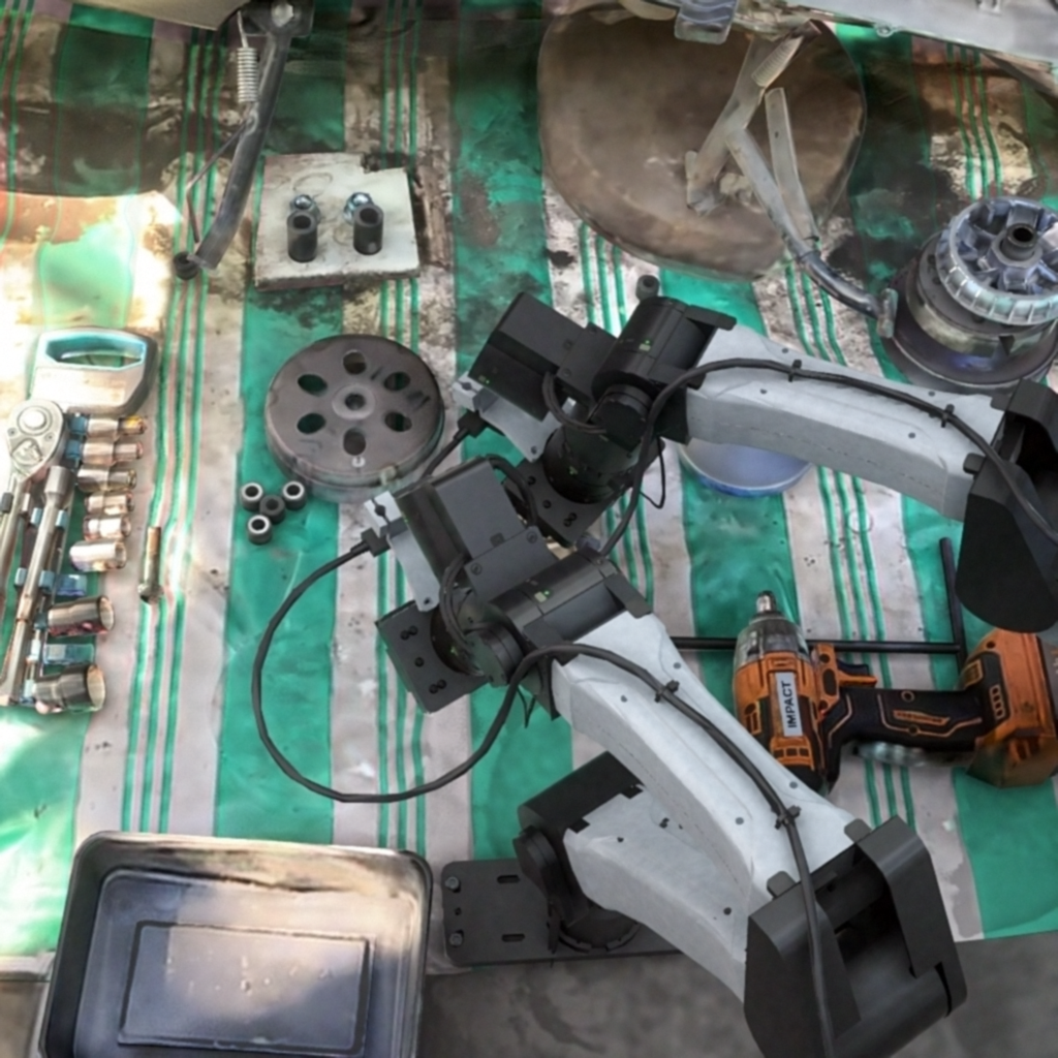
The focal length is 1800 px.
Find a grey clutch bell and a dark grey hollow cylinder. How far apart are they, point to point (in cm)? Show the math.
Grey clutch bell: at (349, 409), depth ≈ 136.3 cm
Dark grey hollow cylinder: at (306, 250), depth ≈ 144.9 cm
Difference in the image plane ≈ 14.1 cm
Depth difference = 144.9 − 136.3 = 8.6 cm
Distance = √(difference in the image plane² + depth difference²) = √(14.1² + 8.6²) = 16.5 cm
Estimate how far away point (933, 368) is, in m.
1.434
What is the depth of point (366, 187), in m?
1.510
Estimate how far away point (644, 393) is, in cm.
109.2
